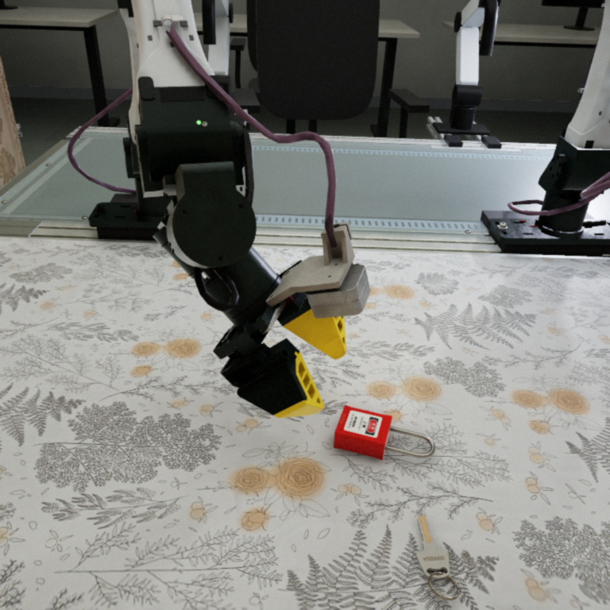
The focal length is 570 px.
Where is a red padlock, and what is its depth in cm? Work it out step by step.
Location: (362, 429)
Edges: (337, 425), (435, 450)
Apparent size = sqrt((435 - 337)^2 + (450 - 425)^2) = 101 px
Physical size ≈ 8.8 cm
Depth = focal length * physical size / apparent size = 570 * 8.8 / 101 = 49.7 cm
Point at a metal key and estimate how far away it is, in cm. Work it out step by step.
Location: (428, 557)
Edges: (417, 523), (452, 600)
Apparent size = sqrt((452 - 417)^2 + (600 - 523)^2) = 85 px
Physical size ≈ 6.5 cm
Depth = focal length * physical size / apparent size = 570 * 6.5 / 85 = 43.6 cm
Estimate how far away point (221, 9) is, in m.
1.339
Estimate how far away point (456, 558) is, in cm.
42.9
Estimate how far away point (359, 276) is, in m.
0.445
